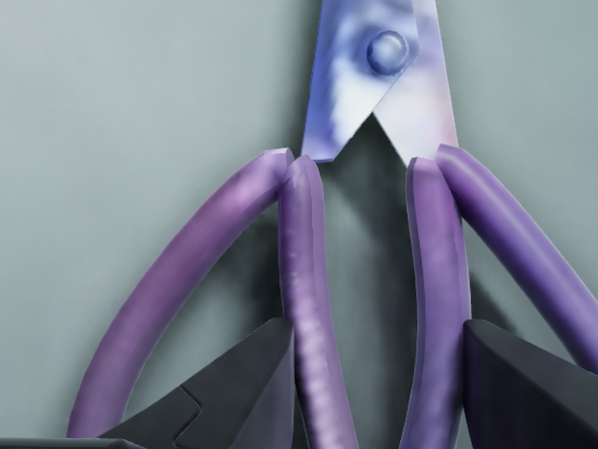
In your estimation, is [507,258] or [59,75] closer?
[507,258]

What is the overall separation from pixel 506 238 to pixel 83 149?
85mm

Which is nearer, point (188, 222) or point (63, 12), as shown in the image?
point (188, 222)

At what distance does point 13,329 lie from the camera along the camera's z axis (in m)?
0.125

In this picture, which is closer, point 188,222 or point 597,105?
point 188,222

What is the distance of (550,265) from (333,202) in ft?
0.140

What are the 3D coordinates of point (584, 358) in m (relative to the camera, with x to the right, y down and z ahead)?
(0.047, 0.022, 0.102)

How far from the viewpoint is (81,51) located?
131 millimetres

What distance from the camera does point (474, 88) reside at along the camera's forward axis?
0.420 feet

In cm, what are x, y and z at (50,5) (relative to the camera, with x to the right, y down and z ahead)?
(-5.4, -4.8, 13.4)

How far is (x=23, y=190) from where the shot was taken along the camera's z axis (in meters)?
0.128

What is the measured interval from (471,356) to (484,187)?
1.12 inches

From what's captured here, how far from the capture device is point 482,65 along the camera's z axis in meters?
0.129

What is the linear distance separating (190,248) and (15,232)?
0.044 m

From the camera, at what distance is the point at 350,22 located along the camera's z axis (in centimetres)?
11.5

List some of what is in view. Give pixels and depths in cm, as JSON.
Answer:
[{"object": "purple handled scissors", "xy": [368, 46], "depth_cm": 11.3}]

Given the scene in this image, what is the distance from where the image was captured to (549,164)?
0.413 feet

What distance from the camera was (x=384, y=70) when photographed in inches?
4.39
